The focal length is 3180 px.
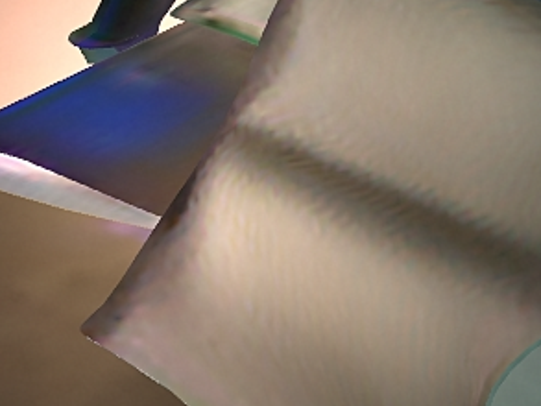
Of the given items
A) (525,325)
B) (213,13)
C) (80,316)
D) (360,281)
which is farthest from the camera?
(213,13)

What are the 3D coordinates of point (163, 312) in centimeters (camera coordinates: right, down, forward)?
(-1.9, 2.0, 57.6)

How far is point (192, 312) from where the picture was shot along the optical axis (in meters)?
0.573

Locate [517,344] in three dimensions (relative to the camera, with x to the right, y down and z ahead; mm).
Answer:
(39, 22, 502)

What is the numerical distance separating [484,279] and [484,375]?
0.78 inches

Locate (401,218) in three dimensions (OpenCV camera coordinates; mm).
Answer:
(22, 3, 537)

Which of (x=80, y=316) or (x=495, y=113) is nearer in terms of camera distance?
(x=495, y=113)

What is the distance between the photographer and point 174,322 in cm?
57.5

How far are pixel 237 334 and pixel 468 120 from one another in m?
0.062

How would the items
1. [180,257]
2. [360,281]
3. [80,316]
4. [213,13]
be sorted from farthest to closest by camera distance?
1. [213,13]
2. [80,316]
3. [180,257]
4. [360,281]

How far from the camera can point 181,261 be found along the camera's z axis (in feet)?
1.890

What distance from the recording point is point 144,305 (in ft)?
1.899

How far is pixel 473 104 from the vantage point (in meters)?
0.538

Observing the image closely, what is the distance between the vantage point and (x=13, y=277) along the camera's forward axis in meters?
0.654

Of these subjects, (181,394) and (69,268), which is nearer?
(181,394)

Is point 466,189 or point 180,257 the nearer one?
point 466,189

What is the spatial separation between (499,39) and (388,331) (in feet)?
0.177

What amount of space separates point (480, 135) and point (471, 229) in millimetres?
17

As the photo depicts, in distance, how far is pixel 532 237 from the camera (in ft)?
1.695

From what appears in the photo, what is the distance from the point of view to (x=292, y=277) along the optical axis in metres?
0.554

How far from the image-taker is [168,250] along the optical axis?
578 mm

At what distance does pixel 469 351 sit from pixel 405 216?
0.035m

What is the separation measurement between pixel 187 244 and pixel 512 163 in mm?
76
